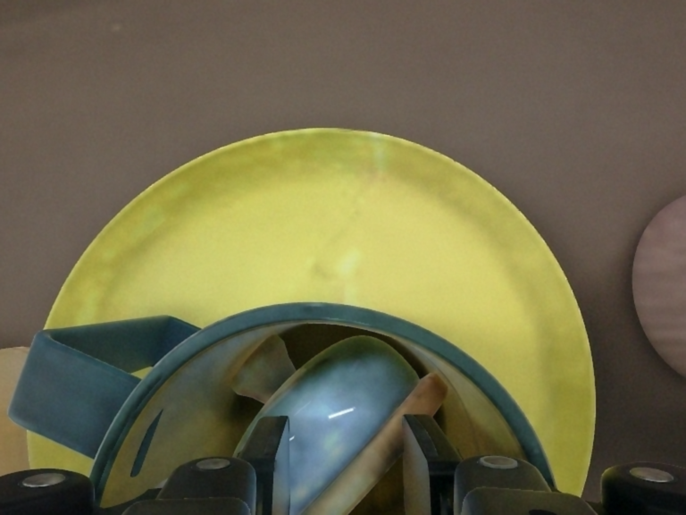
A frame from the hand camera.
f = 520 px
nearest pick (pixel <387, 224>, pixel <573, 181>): pixel <387, 224>
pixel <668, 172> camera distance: 21.6 centimetres
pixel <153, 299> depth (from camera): 18.6 centimetres
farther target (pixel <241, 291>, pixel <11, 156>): pixel <11, 156>
